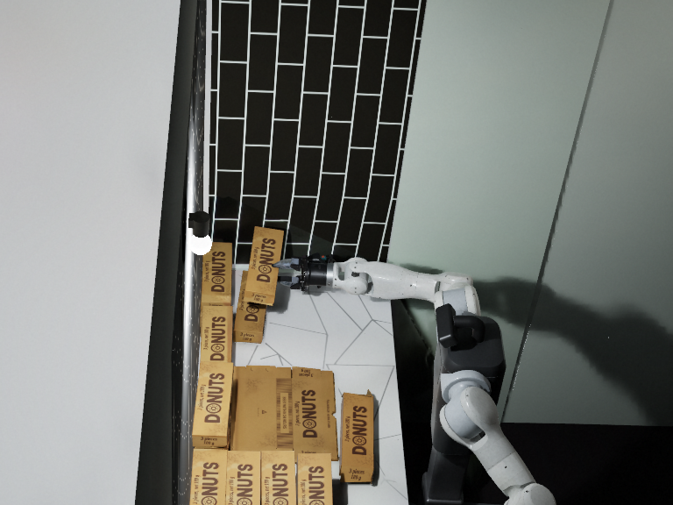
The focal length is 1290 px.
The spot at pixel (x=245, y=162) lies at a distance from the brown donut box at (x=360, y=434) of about 0.93 m.
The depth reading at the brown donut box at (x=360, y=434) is 3.83 m.
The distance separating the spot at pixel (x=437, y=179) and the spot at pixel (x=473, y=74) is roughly 0.41 m.
